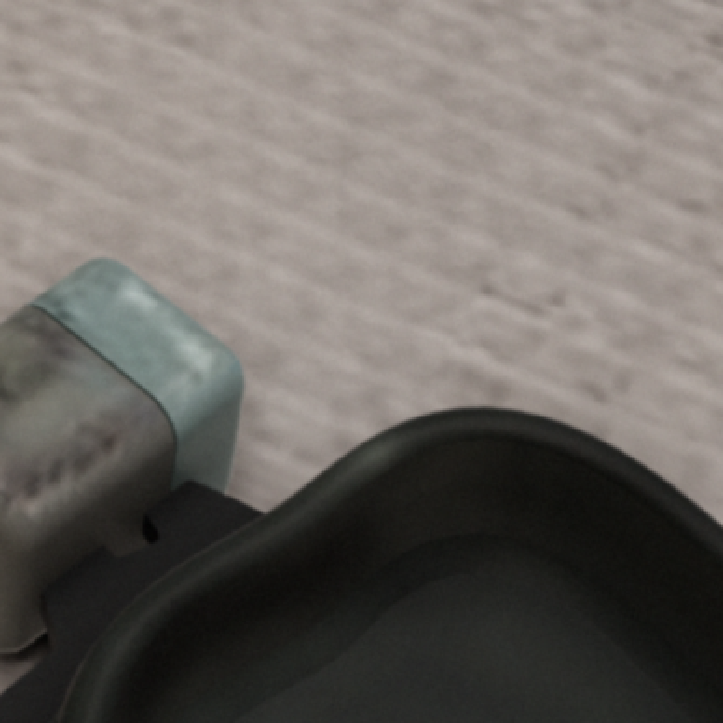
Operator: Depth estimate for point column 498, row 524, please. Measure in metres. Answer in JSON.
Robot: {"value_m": 0.461}
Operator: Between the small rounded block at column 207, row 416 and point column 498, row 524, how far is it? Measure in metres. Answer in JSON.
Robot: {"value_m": 0.033}
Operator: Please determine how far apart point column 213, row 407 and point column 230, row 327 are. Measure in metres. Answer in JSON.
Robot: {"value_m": 0.037}
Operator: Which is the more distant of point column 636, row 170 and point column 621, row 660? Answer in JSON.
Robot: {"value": "point column 636, row 170"}
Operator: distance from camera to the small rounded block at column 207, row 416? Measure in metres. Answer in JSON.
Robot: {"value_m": 0.468}
